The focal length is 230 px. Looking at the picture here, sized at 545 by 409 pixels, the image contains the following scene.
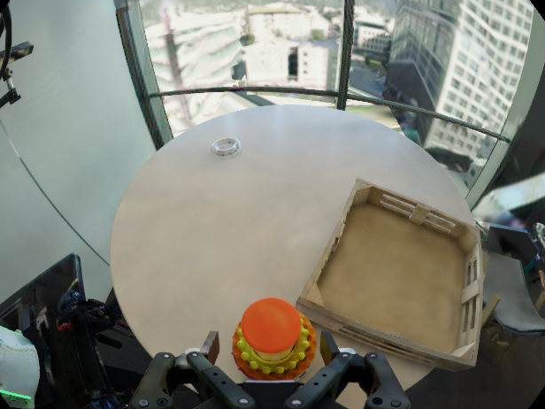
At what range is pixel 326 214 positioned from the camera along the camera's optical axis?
444 millimetres

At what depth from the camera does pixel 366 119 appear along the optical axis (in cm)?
73.6

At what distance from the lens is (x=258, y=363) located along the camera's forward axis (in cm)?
16.5

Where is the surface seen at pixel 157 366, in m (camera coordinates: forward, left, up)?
(0.102, 0.070, -0.099)

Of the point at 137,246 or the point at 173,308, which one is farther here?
the point at 137,246

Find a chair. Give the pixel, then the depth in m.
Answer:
(500, 270), 0.928 m

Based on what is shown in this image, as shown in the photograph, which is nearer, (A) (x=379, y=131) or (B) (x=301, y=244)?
(B) (x=301, y=244)

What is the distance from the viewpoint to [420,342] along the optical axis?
0.839 feet

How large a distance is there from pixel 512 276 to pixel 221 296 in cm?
183.0

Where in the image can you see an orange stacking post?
[266,317]

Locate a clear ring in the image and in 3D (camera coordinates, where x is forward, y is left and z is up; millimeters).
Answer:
(218, 143), at (599, 150, 167)

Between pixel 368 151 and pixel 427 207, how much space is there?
0.269 metres

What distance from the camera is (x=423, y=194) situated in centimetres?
47.7

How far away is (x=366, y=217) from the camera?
16.94 inches

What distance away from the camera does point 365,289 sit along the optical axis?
0.328m

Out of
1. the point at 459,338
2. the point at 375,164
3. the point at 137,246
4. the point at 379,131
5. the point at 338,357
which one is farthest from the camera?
the point at 379,131

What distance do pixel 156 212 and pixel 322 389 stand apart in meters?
0.470

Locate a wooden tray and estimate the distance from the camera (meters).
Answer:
(376,265), 0.358 meters

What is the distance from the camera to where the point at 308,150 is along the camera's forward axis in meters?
0.595

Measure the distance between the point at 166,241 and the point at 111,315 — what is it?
10.59 inches

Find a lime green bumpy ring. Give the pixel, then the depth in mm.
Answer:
(249, 357), 169 mm

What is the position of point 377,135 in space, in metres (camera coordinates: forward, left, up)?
(0.663, -0.341, 0.225)
